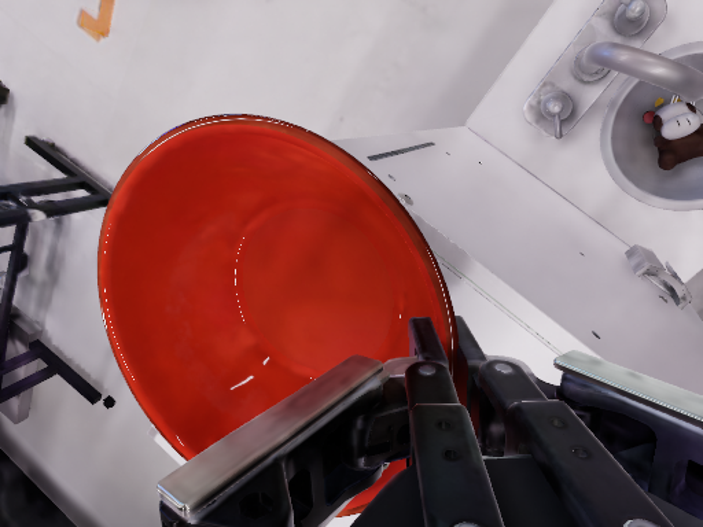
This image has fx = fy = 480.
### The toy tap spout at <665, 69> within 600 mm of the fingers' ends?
Yes.

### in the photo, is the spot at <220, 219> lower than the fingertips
No.

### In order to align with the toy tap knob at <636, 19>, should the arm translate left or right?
right

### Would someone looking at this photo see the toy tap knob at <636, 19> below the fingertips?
No.

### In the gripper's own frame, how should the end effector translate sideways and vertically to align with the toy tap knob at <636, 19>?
232 mm right and 166 mm up.

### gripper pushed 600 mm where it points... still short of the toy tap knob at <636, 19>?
No.

